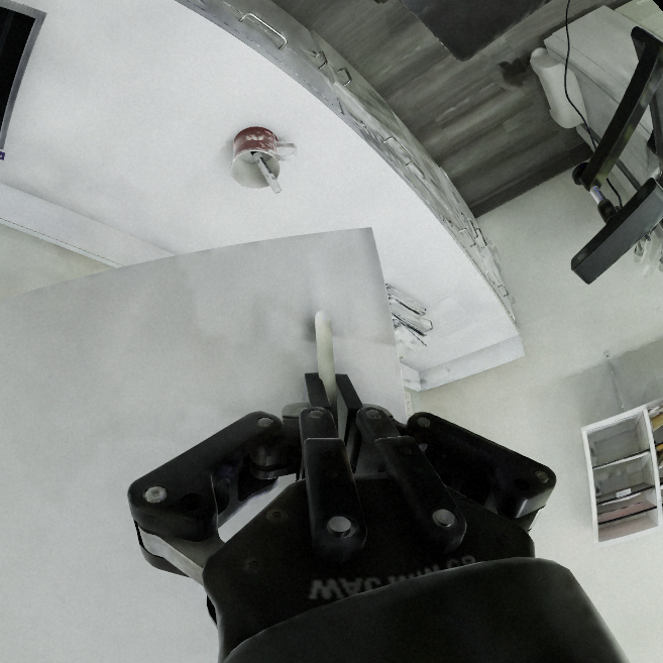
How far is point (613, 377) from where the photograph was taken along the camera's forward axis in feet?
4.024

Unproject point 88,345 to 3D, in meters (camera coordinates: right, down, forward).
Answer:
(-0.168, 0.009, 0.208)

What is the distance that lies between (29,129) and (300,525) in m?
0.850

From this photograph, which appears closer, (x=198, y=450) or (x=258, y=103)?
(x=198, y=450)

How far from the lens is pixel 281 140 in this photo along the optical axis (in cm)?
65.1

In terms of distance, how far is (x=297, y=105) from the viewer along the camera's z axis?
58.3cm

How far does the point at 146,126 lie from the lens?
0.557 m

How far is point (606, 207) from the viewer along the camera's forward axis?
36.3 centimetres

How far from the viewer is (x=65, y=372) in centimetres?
19.9

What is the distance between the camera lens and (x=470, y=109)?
140.9 centimetres

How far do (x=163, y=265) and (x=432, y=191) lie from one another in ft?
3.285

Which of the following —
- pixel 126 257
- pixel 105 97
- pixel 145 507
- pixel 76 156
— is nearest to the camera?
pixel 145 507

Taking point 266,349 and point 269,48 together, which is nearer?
point 266,349

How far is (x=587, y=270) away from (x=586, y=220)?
1.540m

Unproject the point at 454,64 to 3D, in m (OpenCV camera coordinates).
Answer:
(0.589, -1.133, 1.201)

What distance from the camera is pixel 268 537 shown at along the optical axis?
0.235 ft

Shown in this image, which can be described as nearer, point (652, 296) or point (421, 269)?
point (421, 269)

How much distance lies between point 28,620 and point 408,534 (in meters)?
0.252

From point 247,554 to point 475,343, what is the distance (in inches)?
67.26

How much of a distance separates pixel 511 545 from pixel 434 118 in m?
1.801

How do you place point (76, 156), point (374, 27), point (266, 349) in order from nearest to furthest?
point (266, 349), point (76, 156), point (374, 27)

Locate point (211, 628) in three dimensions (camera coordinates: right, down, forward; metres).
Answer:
(-0.052, 0.149, 0.129)

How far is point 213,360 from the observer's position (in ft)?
0.650
